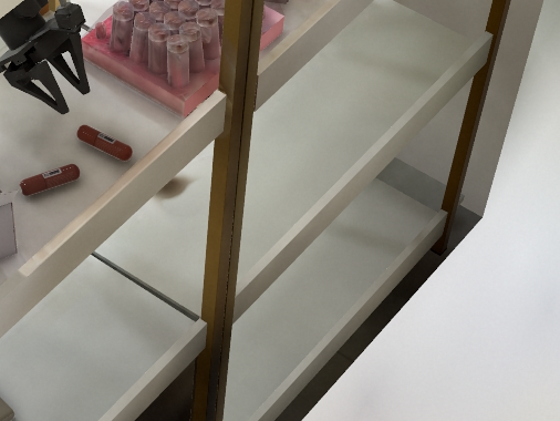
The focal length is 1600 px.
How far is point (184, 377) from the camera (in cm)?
251.4
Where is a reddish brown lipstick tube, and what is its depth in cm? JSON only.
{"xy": [73, 171], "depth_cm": 200.4}
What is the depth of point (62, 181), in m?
2.002
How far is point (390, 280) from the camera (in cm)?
310.4
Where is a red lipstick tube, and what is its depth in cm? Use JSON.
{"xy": [84, 131], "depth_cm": 204.7}
